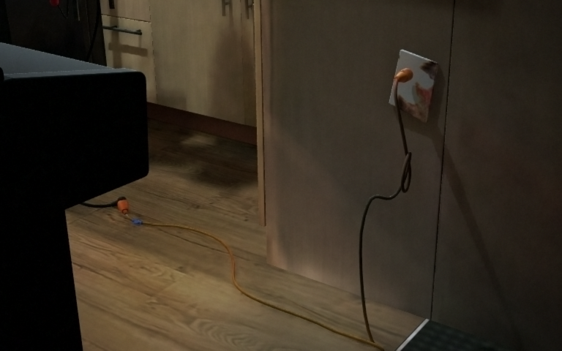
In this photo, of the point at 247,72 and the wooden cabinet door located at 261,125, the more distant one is the point at 247,72.
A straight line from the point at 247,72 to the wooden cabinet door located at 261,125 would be 0.75 m long.
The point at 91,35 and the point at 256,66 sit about 1.28 m from each other.
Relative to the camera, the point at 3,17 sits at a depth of 2.09 m.
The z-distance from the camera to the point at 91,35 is 2.89 m.
